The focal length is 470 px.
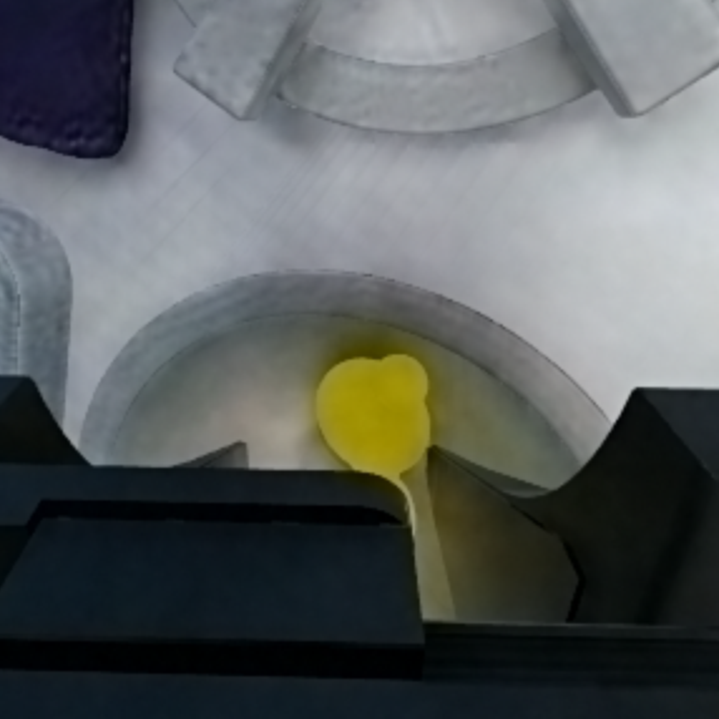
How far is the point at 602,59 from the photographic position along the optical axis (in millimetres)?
63

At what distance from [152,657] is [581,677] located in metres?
0.029

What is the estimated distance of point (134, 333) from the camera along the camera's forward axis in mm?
134

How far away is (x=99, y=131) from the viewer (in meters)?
0.098

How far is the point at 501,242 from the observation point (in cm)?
10.3

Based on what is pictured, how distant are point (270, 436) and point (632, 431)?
162 mm

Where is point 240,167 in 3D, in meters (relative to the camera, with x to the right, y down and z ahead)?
(-0.030, -0.050, 0.105)

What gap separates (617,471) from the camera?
2.46 inches

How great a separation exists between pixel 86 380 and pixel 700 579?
0.144 m

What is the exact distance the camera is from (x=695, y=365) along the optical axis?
0.110 metres

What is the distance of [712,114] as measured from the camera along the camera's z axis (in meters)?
0.083

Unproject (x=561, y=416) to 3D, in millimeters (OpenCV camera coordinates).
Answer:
(45, 6, 120)

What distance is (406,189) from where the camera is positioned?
10.1cm

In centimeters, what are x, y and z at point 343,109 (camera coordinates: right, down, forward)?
(-0.3, -5.4, 8.5)

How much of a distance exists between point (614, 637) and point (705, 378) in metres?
0.088

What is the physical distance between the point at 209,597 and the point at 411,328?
0.276 feet

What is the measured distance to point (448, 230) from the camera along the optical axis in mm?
104
